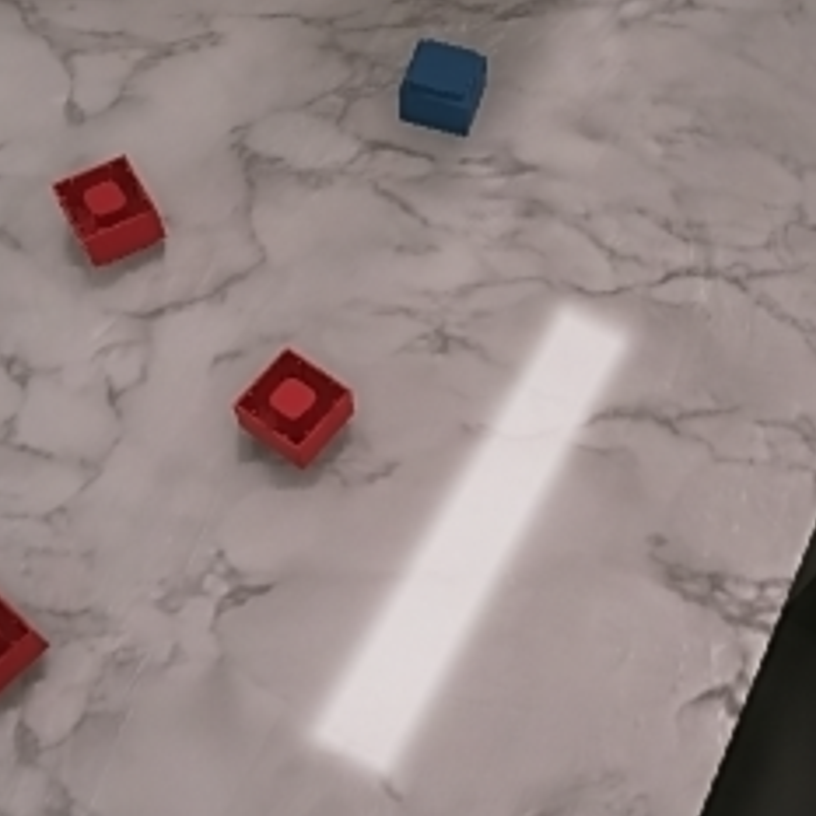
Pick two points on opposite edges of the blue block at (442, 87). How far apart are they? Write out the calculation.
Physical size ≈ 3.7 cm
Edge pixels: (432, 129), (452, 46)
Size in pixels = √((452 − 432)² + (129 − 46)²) = 85 px
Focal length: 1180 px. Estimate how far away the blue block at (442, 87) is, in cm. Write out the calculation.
Distance = focal length × physical size / size in pixels = 1180 × 3.7 / 85 = 51.4 cm
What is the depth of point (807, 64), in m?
0.567
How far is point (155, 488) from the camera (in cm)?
45.1
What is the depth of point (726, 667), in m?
0.440
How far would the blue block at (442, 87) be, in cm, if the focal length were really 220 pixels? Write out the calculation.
Distance = focal length × physical size / size in pixels = 220 × 3.7 / 85 = 9.6 cm
